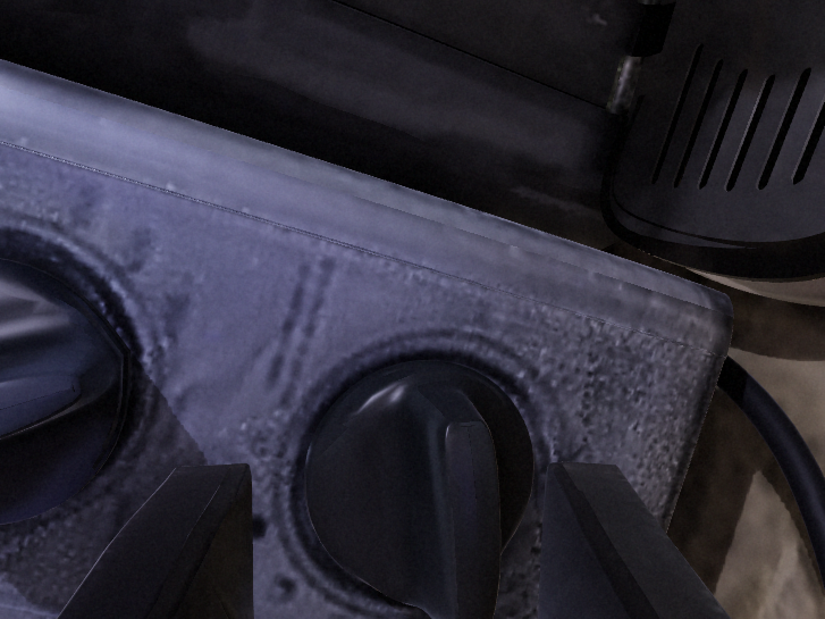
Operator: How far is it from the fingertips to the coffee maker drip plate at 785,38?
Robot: Around 12.8 cm, I'd say.
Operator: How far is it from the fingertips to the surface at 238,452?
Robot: Around 3.7 cm, I'd say.
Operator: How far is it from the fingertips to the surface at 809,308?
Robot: Around 11.5 cm, I'd say.
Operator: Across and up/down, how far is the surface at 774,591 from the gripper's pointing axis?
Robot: The gripper should go 7.1 cm to the right and 3.9 cm down.
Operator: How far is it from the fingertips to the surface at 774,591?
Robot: Around 10.3 cm, I'd say.
